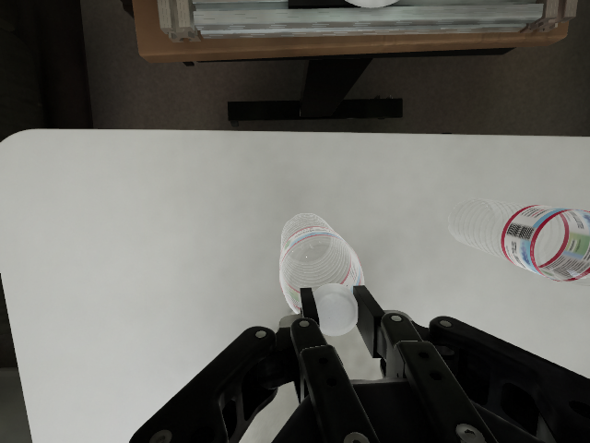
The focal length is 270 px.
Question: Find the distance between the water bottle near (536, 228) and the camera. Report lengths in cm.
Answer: About 23.4 cm

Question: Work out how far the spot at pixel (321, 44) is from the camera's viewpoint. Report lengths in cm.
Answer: About 36.2 cm

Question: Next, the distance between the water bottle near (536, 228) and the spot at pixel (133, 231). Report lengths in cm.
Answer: About 44.6 cm

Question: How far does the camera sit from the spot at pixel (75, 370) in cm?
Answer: About 39.5 cm

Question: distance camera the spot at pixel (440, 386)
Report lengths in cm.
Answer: About 7.4 cm

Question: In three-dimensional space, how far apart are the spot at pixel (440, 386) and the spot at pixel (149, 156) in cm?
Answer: About 37.5 cm

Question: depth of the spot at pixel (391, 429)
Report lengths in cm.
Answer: About 6.9 cm

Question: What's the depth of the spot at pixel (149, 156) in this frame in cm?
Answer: About 34.5 cm

